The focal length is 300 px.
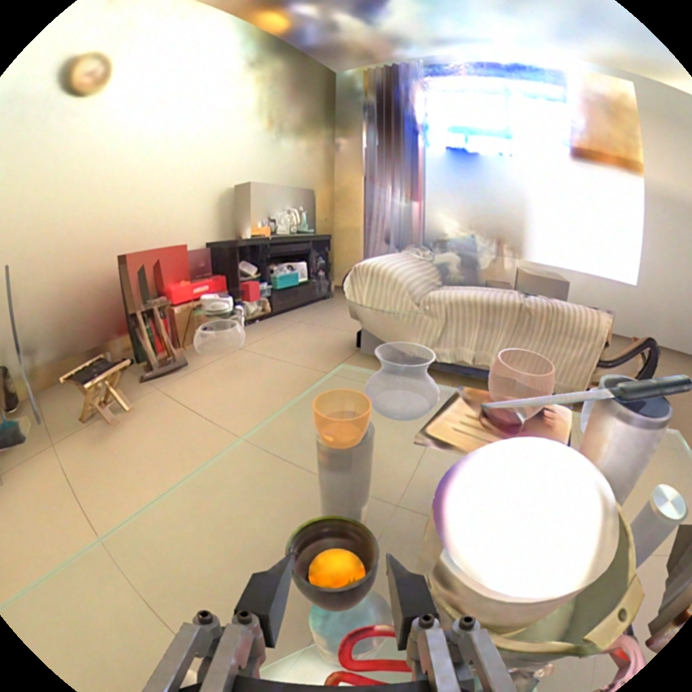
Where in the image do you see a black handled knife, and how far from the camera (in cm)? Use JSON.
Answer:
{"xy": [674, 384], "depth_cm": 15.2}

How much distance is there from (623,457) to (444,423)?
0.22m

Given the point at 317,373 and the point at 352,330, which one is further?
the point at 352,330

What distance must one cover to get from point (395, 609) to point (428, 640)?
1.58 inches

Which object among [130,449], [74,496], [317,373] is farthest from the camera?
[317,373]

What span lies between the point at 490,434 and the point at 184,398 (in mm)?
1245

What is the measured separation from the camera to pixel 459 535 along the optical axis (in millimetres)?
112

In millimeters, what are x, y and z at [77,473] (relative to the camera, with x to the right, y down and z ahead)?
(-920, 436, 677)

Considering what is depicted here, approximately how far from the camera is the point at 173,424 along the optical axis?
101.0 cm

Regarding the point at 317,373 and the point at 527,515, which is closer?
the point at 527,515

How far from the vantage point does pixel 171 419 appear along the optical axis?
3.400 ft

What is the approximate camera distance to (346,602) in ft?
0.47

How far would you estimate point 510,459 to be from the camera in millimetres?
150

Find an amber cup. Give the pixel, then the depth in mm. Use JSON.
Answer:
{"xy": [347, 429], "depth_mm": 317}

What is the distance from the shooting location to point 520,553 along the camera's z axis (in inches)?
3.72

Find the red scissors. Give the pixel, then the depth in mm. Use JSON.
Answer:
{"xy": [347, 656], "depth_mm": 117}

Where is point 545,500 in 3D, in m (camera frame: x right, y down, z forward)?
(0.103, 0.080, 0.118)

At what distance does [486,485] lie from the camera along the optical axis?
0.451 feet

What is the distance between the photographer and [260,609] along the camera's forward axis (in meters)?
0.07

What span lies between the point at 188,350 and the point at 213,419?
827 mm

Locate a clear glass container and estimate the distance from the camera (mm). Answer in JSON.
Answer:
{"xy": [407, 369], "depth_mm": 363}
